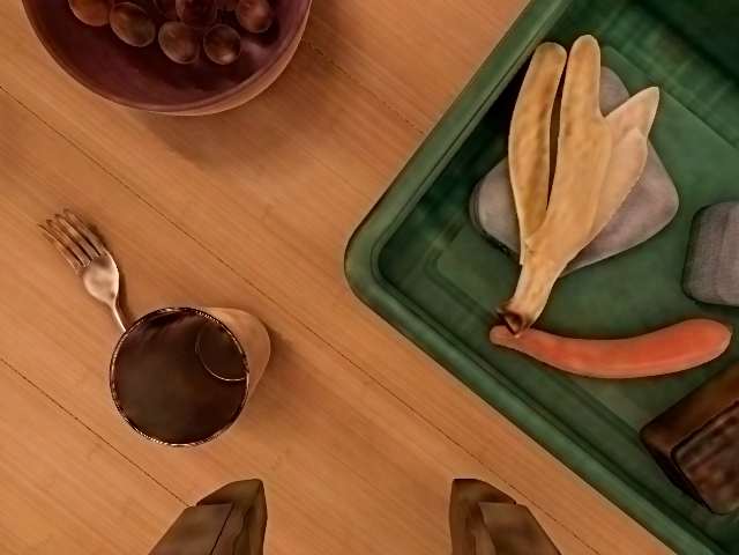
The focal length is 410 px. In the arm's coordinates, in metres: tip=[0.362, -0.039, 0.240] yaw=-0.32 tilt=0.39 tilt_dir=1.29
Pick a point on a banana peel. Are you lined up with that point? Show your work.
Banana peel: pixel (595, 152)
Spot straight below the gripper: (370, 349)
Error right in the picture ≈ 0.124 m
Error up in the picture ≈ 0.118 m
Picture right, in the arm's axes = (cos(yaw), sin(yaw)) = (cos(-0.32), sin(-0.32)) = (0.949, -0.315)
Picture up, in the arm's axes = (-sin(yaw), cos(yaw)) = (0.315, 0.949)
Move = error right × picture right + error up × picture up = 0.124 × (0.949, -0.315) + 0.118 × (0.315, 0.949) = (0.155, 0.073) m
Goal = tip + move = (0.362, -0.039) + (0.155, 0.073) = (0.517, 0.034) m
Length of the move = √(0.155² + 0.073²) = 0.171 m
Lined up (within 0.02 m)? 0.171 ≥ 0.02, so no
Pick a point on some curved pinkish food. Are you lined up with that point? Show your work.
Curved pinkish food: pixel (706, 333)
Spot straight below the gripper: (370, 349)
Error right in the picture ≈ 0.201 m
Error up in the picture ≈ 0.015 m
Picture right, in the arm's axes = (cos(yaw), sin(yaw)) = (cos(-0.32), sin(-0.32)) = (0.949, -0.315)
Picture up, in the arm's axes = (-sin(yaw), cos(yaw)) = (0.315, 0.949)
Move = error right × picture right + error up × picture up = 0.201 × (0.949, -0.315) + 0.015 × (0.315, 0.949) = (0.195, -0.049) m
Goal = tip + move = (0.362, -0.039) + (0.195, -0.049) = (0.557, -0.088) m
Length of the move = √(0.195² + (-0.049)²) = 0.201 m
Lined up (within 0.02 m)? 0.201 ≥ 0.02, so no
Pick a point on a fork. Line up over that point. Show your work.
Fork: pixel (105, 281)
Spot straight below the gripper: (370, 349)
Error right in the picture ≈ -0.178 m
Error up in the picture ≈ 0.046 m
Picture right, in the arm's axes = (cos(yaw), sin(yaw)) = (cos(-0.32), sin(-0.32)) = (0.949, -0.315)
Picture up, in the arm's axes = (-sin(yaw), cos(yaw)) = (0.315, 0.949)
Move = error right × picture right + error up × picture up = -0.178 × (0.949, -0.315) + 0.046 × (0.315, 0.949) = (-0.154, 0.100) m
Goal = tip + move = (0.362, -0.039) + (-0.154, 0.100) = (0.208, 0.061) m
Length of the move = √((-0.154)² + 0.100²) = 0.184 m
Lined up to begin with (within 0.02 m)? 0.184 ≥ 0.02, so no
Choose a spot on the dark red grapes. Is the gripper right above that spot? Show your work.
Dark red grapes: pixel (256, 15)
Spot straight below the gripper: (370, 349)
Error right in the picture ≈ -0.066 m
Error up in the picture ≈ 0.205 m
Picture right, in the arm's axes = (cos(yaw), sin(yaw)) = (cos(-0.32), sin(-0.32)) = (0.949, -0.315)
Picture up, in the arm's axes = (-sin(yaw), cos(yaw)) = (0.315, 0.949)
Move = error right × picture right + error up × picture up = -0.066 × (0.949, -0.315) + 0.205 × (0.315, 0.949) = (0.002, 0.215) m
Goal = tip + move = (0.362, -0.039) + (0.002, 0.215) = (0.364, 0.176) m
Length of the move = √(0.002² + 0.215²) = 0.215 m
Lined up (within 0.02 m)? 0.215 ≥ 0.02, so no
